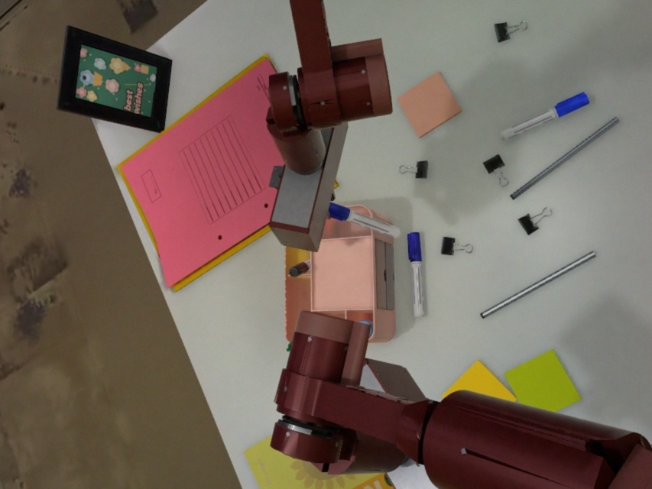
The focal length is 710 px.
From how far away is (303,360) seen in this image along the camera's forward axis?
50.8 cm

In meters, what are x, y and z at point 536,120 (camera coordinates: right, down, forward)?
(0.298, -0.176, 1.021)

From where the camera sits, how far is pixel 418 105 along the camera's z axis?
1102 mm

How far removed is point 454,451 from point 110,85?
1021 mm

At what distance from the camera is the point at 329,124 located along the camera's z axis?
621mm

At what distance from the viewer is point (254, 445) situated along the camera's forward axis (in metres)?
1.14

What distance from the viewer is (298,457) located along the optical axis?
495mm

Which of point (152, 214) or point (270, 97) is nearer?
point (270, 97)

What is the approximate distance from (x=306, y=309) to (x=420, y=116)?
343 mm

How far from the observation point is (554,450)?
0.35 metres

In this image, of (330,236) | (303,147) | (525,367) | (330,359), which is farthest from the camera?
(330,236)

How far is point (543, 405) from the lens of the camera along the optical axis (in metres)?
0.98

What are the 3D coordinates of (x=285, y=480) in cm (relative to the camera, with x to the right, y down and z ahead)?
(-6.3, 36.7, 111.0)

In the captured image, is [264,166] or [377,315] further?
[264,166]

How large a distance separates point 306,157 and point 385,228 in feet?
0.91

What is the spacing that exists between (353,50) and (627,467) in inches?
15.77

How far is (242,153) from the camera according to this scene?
1202mm
